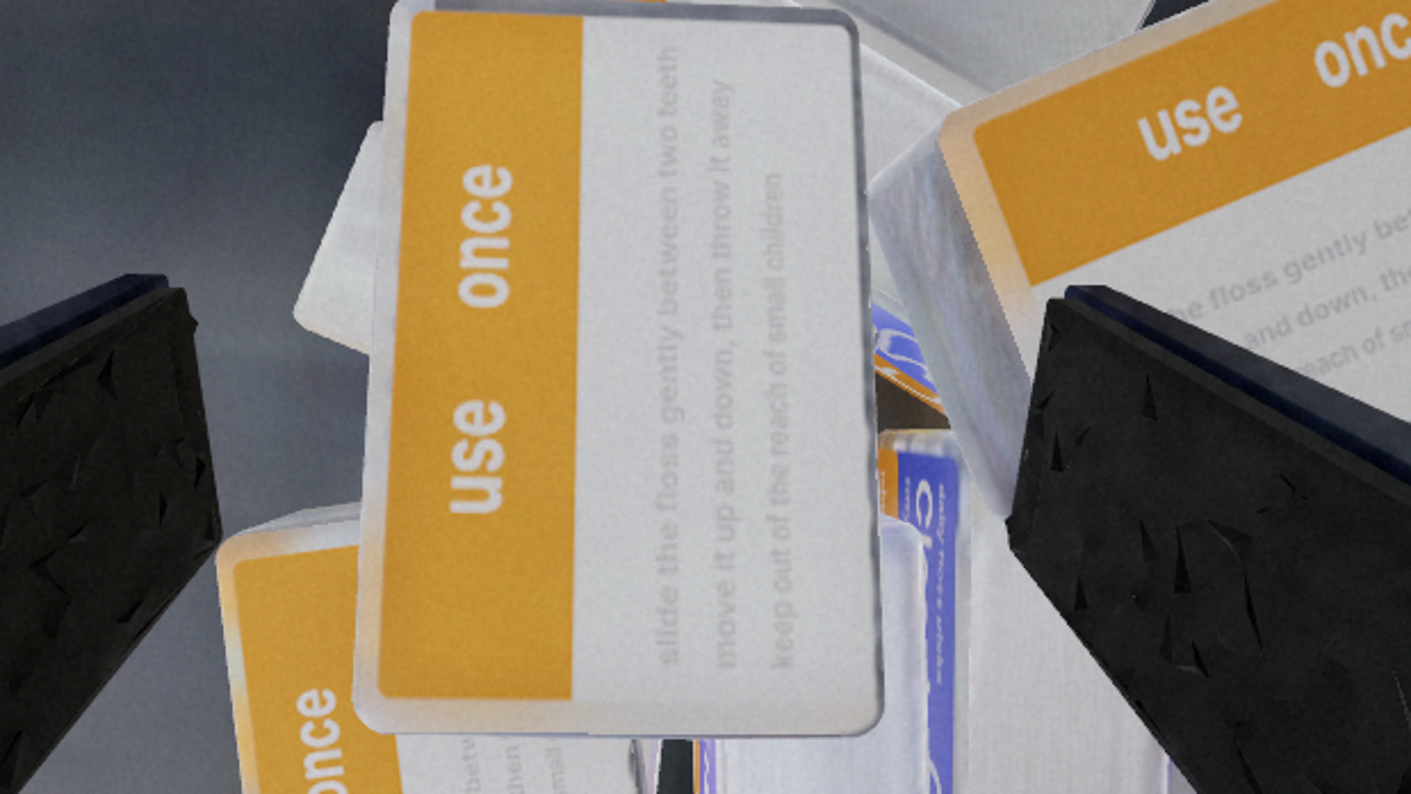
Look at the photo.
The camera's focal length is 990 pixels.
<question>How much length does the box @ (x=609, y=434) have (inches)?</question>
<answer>Around 3.3 inches, longest side.</answer>
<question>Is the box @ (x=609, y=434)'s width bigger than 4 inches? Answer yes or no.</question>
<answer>no</answer>
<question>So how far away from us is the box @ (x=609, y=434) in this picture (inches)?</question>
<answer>About 4.3 inches.</answer>
